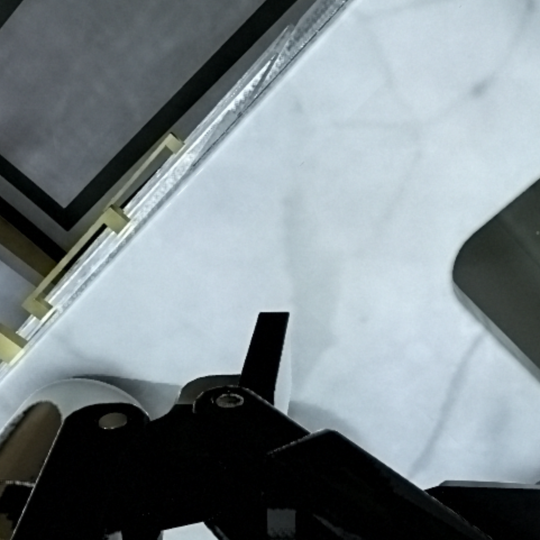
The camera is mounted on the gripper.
(1) Relative to the hand, does the point at 67,325 fall on the left or right?
Solution: left
(2) Do you know how far the fingertips are from the point at 449,328, in metres? Number only.
Solution: 0.086
(3) Forward distance along the approach axis, fingertips to the point at 67,325, in metres? Number only.
Solution: 0.077
